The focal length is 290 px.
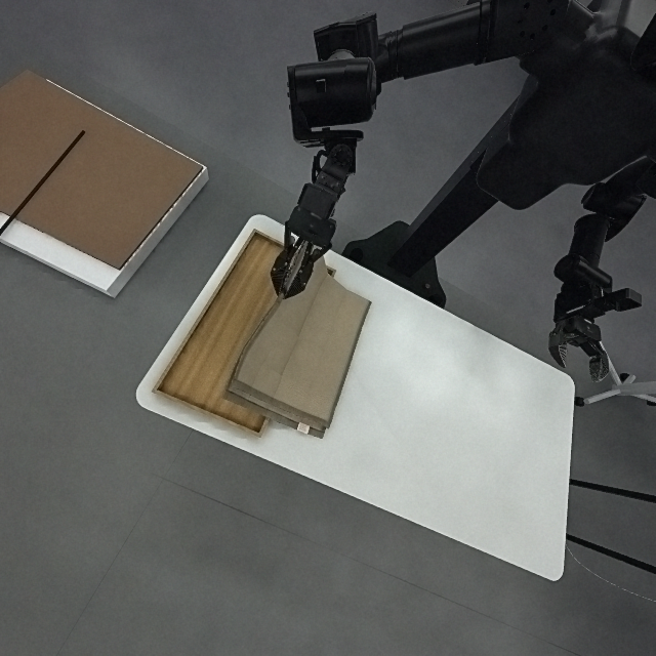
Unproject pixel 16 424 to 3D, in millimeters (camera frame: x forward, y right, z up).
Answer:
(1185, -1274, -397)

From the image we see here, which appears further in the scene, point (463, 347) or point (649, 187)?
point (463, 347)

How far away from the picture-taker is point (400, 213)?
204.1cm

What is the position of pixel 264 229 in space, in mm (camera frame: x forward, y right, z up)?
(848, -185, 290)

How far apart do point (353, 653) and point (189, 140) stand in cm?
278.0

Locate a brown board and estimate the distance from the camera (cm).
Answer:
(99,218), 138.7 cm

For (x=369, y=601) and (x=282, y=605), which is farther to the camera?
(x=369, y=601)

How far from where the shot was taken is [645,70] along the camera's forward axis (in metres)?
0.445

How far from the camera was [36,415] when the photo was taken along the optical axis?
1.210 metres

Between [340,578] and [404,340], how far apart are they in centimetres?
122.2

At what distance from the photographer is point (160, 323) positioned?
4.705 feet

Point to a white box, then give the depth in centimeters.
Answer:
[94, 272], 133.3 centimeters

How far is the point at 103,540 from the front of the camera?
1.155 m

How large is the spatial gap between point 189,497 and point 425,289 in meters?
1.490

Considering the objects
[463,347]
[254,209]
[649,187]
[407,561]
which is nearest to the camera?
[649,187]

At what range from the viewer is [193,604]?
1.173m

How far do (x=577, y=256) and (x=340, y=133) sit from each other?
0.774 m

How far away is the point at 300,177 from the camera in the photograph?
1.903 meters

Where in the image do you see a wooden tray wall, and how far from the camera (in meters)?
[180, 351], 0.671 meters

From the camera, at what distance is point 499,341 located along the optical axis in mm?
952
